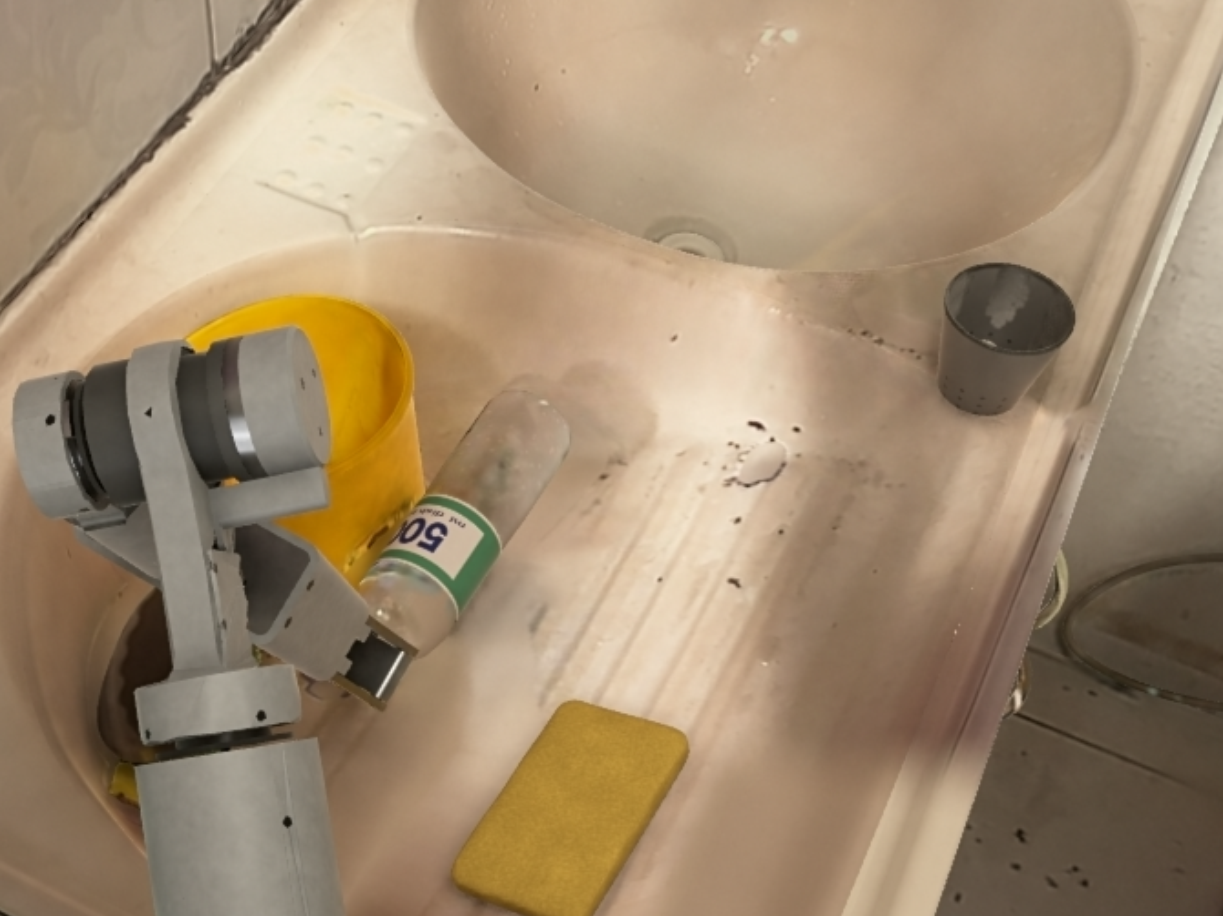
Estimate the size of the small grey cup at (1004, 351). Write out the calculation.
Real size ≈ 7.6 cm
Edges: (999, 413), (1013, 264)
Size in pixels = √((1013 − 999)² + (413 − 264)²) = 150 px
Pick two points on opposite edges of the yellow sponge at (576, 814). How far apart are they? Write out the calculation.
Real size ≈ 7.1 cm
Edges: (511, 774), (633, 849)
Size in pixels = √((633 − 511)² + (849 − 774)²) = 143 px
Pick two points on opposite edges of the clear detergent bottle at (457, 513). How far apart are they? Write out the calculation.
Real size ≈ 5.2 cm
Edges: (425, 491), (504, 547)
Size in pixels = √((504 − 425)² + (547 − 491)²) = 97 px
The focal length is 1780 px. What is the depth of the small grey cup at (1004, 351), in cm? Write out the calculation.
Depth = focal length × real size / size in pixels = 1780 × 7.6 / 150 = 90.2 cm
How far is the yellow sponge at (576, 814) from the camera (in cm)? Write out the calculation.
Depth = focal length × real size / size in pixels = 1780 × 7.1 / 143 = 88.4 cm
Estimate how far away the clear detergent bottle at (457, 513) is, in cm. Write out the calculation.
Depth = focal length × real size / size in pixels = 1780 × 5.2 / 97 = 95.4 cm
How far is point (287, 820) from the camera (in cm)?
52.7
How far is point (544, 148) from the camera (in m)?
1.33
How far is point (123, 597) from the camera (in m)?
1.02
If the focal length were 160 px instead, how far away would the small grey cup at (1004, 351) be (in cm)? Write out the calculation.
Depth = focal length × real size / size in pixels = 160 × 7.6 / 150 = 8.1 cm
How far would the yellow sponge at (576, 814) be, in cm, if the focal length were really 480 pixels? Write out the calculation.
Depth = focal length × real size / size in pixels = 480 × 7.1 / 143 = 23.8 cm
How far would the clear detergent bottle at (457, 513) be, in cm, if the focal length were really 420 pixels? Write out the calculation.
Depth = focal length × real size / size in pixels = 420 × 5.2 / 97 = 22.5 cm
